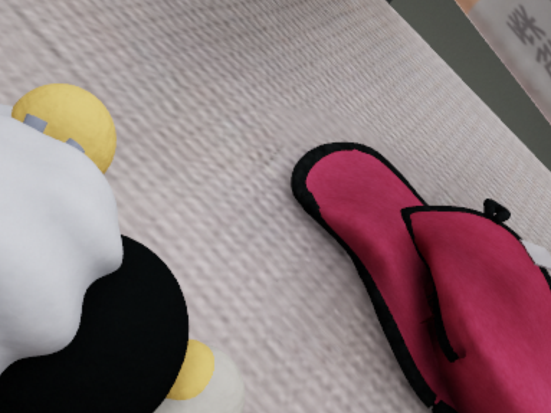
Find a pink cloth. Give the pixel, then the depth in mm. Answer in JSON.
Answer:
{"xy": [501, 297], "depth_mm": 308}

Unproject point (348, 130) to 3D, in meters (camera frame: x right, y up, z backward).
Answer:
(0.045, 0.047, -0.416)

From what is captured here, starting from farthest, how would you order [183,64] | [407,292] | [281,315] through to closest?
1. [183,64]
2. [407,292]
3. [281,315]

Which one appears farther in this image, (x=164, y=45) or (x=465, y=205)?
(x=465, y=205)

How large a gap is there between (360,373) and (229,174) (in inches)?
4.31

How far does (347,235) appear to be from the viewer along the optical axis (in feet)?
1.079

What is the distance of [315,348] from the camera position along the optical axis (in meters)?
0.288

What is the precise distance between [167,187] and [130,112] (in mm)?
42

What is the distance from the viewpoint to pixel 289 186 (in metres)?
0.347

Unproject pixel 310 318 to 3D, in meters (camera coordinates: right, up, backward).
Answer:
(0.015, -0.049, -0.297)

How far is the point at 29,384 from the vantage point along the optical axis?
148mm

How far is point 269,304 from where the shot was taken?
28.7 centimetres

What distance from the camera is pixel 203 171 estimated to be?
312 millimetres

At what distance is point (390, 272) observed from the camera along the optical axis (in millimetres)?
320

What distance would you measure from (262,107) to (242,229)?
0.095 m

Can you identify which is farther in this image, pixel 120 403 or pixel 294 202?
pixel 294 202

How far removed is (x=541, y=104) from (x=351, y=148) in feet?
0.508

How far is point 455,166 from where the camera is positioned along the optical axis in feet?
1.569
